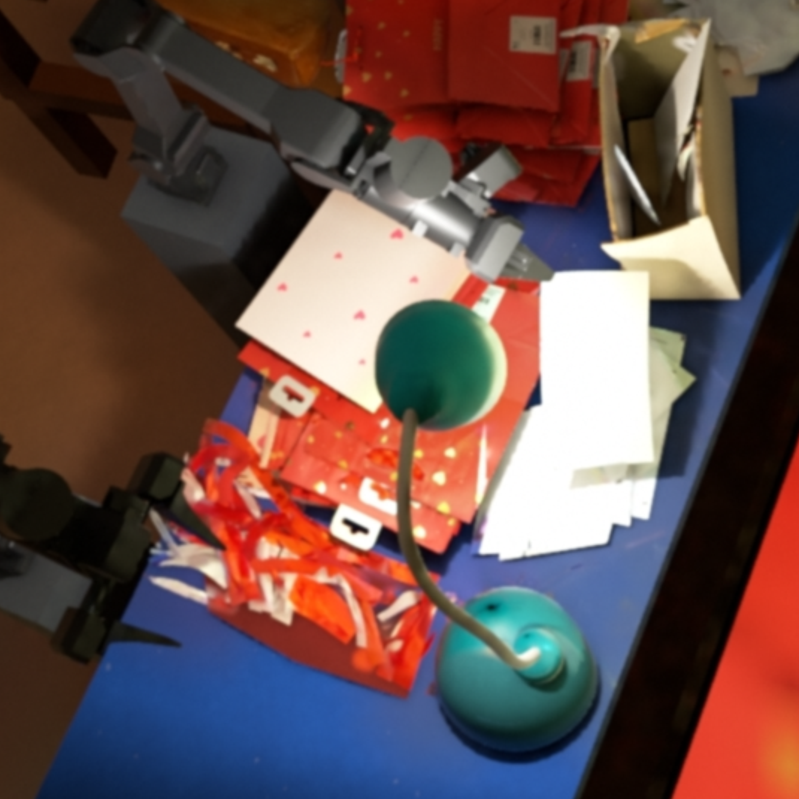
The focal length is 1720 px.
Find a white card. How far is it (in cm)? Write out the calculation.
Location: (601, 414)
Edge pixels: (593, 272), (598, 465)
Size in pixels = √((598 − 593)² + (465 − 272)²) = 193 px
Real size ≈ 19.3 cm
Distance = focal length × real size / size in pixels = 1720 × 19.3 / 193 = 172.0 cm
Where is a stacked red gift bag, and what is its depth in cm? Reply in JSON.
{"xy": [586, 63], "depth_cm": 191.6}
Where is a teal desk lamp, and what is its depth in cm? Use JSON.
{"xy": [427, 374], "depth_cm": 131.2}
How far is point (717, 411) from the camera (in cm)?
176.4
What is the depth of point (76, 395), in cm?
247.6
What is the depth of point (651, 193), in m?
1.883
